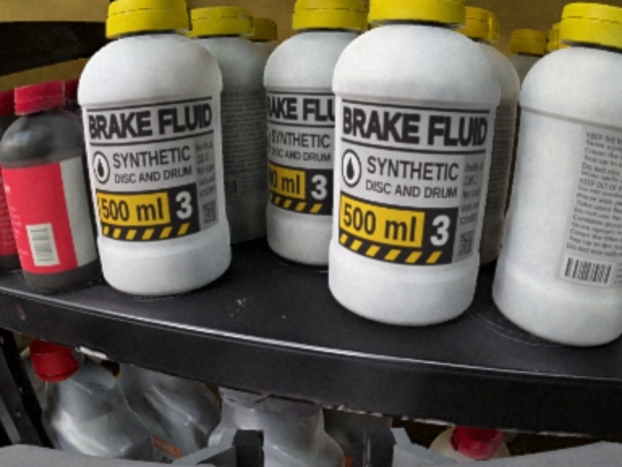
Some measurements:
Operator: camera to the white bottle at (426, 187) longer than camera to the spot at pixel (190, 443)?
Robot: No
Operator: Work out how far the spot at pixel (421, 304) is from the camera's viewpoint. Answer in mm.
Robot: The depth is 199 mm.
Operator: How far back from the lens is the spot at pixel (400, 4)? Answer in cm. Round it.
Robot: Looks like 17 cm.
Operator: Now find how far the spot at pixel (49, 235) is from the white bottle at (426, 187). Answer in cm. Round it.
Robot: Approximately 19 cm.
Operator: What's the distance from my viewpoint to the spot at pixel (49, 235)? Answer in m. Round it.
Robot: The camera is 0.22 m from the spot at pixel (49, 235).
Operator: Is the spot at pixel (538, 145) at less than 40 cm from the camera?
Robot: Yes
